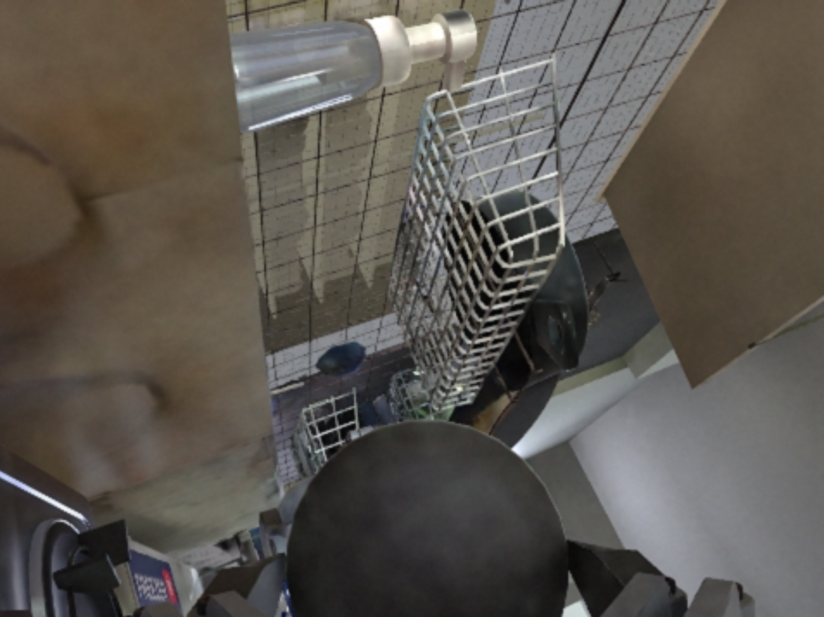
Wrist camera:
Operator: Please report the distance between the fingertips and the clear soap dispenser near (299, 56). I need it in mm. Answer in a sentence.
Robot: Measured at the fingertips, my distance to the clear soap dispenser is 306 mm.
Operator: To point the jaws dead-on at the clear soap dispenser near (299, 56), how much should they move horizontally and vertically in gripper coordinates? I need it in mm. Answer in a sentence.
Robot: Aligning the claw with the clear soap dispenser near (299, 56) in the tool frame takes 66 mm to the left and 235 mm up.
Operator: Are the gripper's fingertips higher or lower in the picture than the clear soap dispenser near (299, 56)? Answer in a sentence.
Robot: In the picture, the gripper's fingertips appear lower than the clear soap dispenser near (299, 56).
